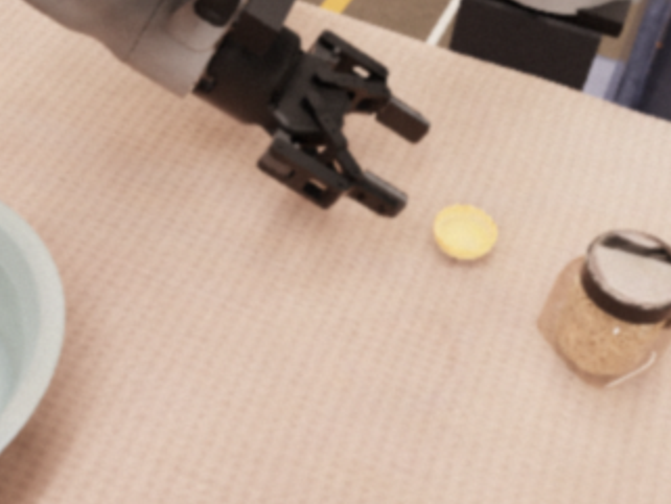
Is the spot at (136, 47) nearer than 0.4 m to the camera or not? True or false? false
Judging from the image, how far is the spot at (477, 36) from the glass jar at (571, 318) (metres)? 0.425 m
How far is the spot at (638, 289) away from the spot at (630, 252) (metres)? 0.032 m
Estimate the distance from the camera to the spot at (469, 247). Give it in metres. 0.810 m
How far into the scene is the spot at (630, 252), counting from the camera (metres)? 0.705 m
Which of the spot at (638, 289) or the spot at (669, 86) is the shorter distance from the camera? the spot at (638, 289)
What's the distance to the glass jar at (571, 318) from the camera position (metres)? 0.717 m
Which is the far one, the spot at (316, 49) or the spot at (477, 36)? the spot at (477, 36)
